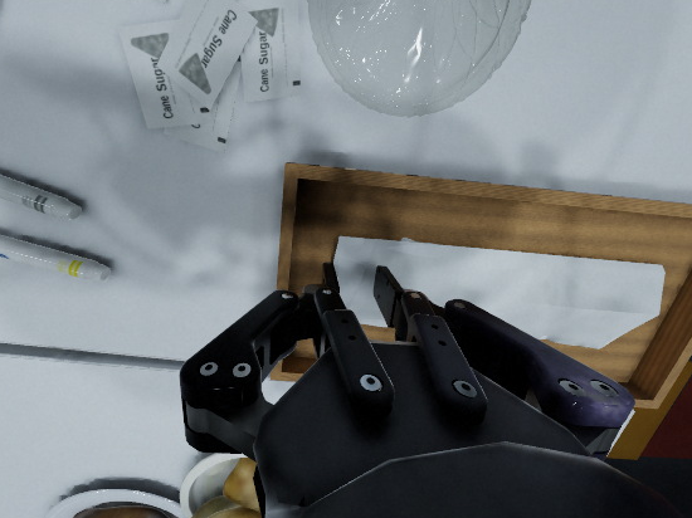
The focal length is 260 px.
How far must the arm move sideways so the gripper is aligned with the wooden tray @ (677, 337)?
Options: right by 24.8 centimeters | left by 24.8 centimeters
right by 24.8 centimeters
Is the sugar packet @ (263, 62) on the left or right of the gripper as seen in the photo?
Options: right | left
left
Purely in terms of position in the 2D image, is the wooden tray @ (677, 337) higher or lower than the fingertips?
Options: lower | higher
lower
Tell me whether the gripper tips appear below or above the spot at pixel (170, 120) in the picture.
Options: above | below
below
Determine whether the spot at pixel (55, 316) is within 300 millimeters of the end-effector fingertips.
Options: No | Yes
Yes
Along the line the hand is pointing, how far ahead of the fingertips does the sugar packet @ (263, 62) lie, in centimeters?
2.4 centimeters
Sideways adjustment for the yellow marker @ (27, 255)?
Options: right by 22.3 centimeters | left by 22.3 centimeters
left by 22.3 centimeters
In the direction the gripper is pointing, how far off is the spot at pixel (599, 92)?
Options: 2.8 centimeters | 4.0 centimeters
2.8 centimeters
